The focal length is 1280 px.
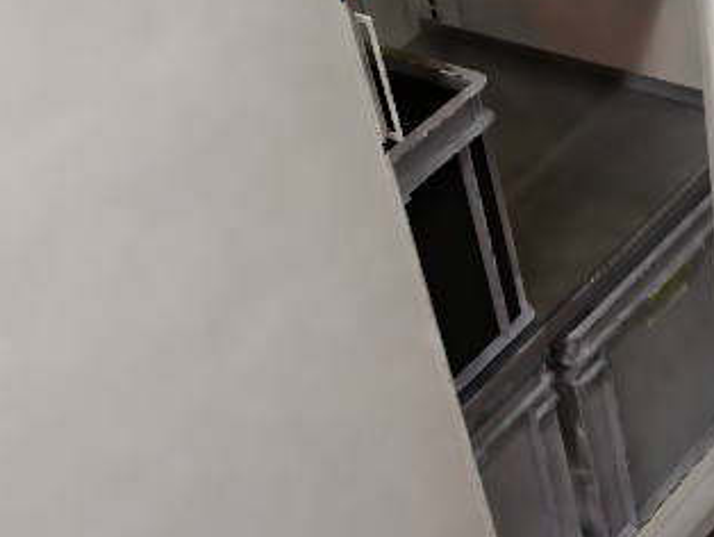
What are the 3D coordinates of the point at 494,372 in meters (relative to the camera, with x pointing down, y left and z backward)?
(0.113, -0.150, -1.388)

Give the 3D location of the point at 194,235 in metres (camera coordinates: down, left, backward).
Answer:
(-0.025, 0.122, -0.959)

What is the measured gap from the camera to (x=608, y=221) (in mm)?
1532

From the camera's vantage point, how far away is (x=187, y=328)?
98.5 centimetres

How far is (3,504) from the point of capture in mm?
913

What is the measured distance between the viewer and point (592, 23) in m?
1.77

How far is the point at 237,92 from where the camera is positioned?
3.099 ft

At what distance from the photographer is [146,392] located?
0.98m

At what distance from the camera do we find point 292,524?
3.771 ft

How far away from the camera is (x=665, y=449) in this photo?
5.728ft

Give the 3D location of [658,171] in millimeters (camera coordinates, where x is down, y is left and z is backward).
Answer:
(-120, -374, -1581)

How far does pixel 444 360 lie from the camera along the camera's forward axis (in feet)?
4.16
